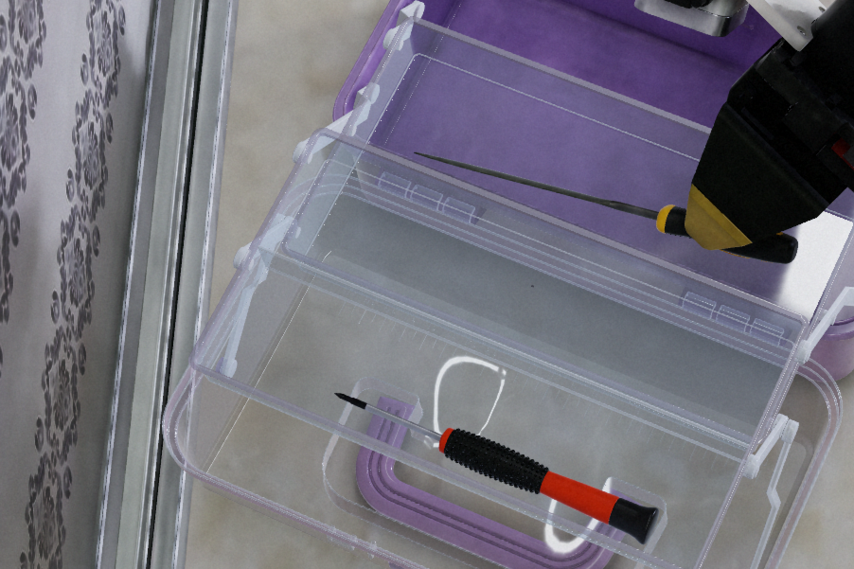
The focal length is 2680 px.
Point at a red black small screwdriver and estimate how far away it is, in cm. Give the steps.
Pixel: (491, 453)
Edges: (341, 399), (654, 528)
Size in pixels = sqrt((654 - 341)**2 + (528 - 399)**2) = 339 px
Actual size ~ 14.2 cm
Distance from the camera = focal length * actual size / size in pixels = 2680 * 14.2 / 339 = 112.3 cm
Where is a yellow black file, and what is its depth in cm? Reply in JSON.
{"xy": [673, 223], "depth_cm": 115.8}
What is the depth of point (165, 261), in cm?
130.3
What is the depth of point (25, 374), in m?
1.117
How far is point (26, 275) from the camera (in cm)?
112.0
